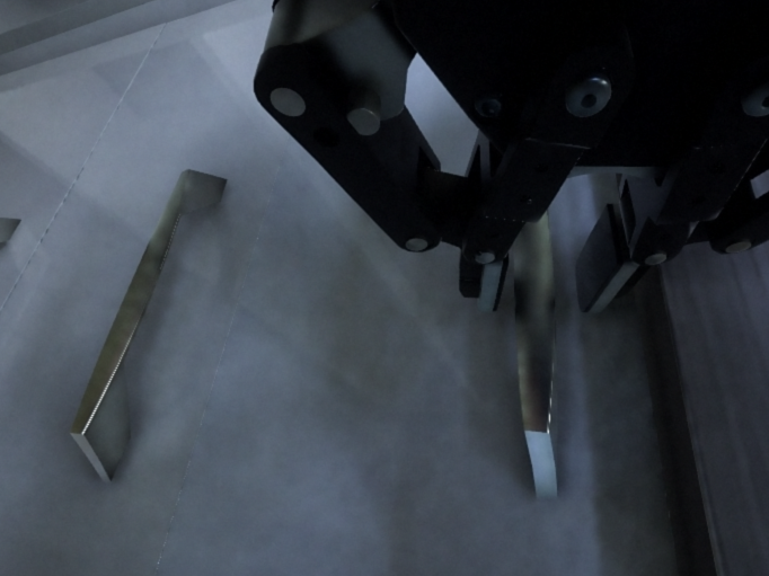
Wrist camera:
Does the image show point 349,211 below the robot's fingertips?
No.
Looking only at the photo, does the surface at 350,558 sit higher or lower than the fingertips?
Lower.
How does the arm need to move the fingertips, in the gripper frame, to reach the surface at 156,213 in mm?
Left by 225mm, up by 103mm, forward by 90mm.
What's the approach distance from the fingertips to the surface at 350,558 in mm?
31mm.
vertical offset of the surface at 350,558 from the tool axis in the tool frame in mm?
Down by 92mm.
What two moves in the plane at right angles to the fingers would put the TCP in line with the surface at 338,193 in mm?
Left by 93mm, up by 87mm.
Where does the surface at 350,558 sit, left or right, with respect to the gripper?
Left.
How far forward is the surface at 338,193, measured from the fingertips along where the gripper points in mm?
52mm.
